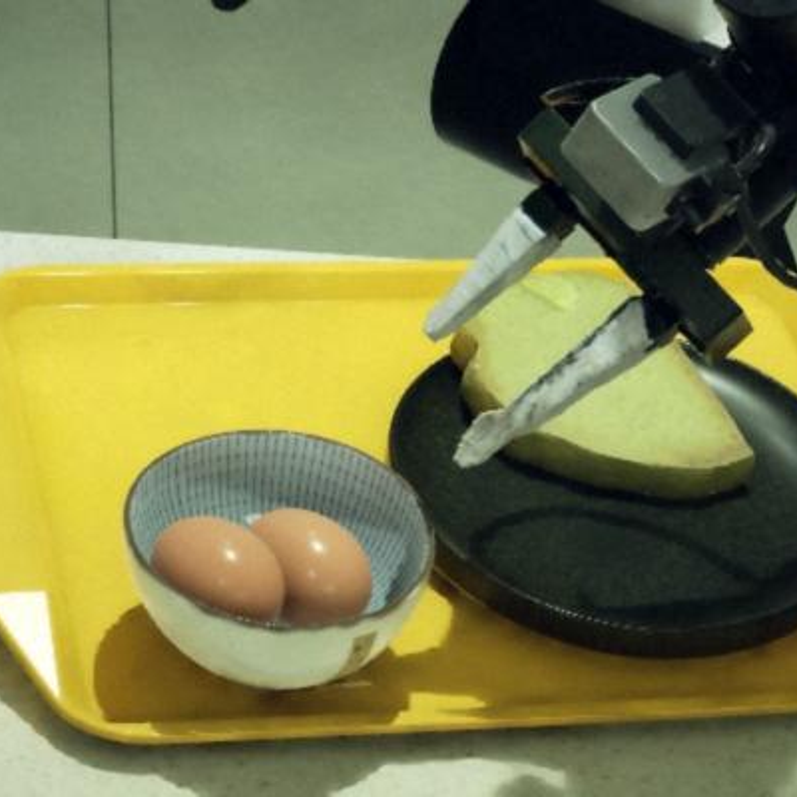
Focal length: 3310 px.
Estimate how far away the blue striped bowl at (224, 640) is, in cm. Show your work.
Physical size ≈ 11.5 cm
Opposite edges: (127, 561), (432, 561)
Size in the image = 432 − 127 = 305 px
Depth = focal length × physical size ÷ size in the image = 3310 × 11.5 ÷ 305 = 124.8 cm
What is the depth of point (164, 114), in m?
3.16
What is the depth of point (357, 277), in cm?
146.3
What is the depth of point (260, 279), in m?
1.45
